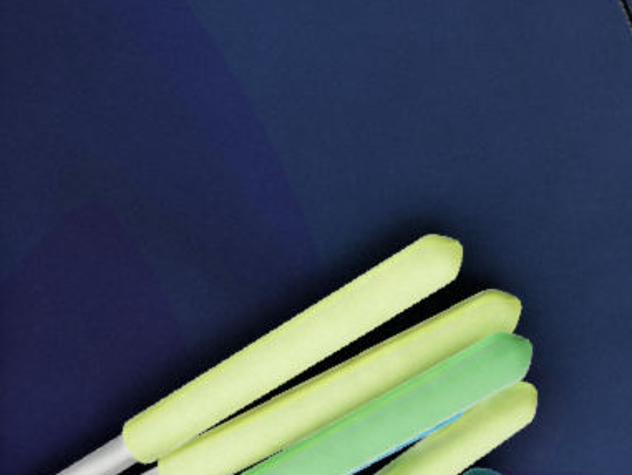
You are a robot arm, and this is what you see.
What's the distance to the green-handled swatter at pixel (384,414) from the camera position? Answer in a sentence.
The camera is 7.5 inches from the green-handled swatter at pixel (384,414).
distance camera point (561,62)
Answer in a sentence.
That's 7.0 inches.
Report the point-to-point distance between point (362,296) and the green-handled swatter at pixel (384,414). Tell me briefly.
approx 1.1 inches
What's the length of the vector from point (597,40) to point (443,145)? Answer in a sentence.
They're about 1.6 inches apart.
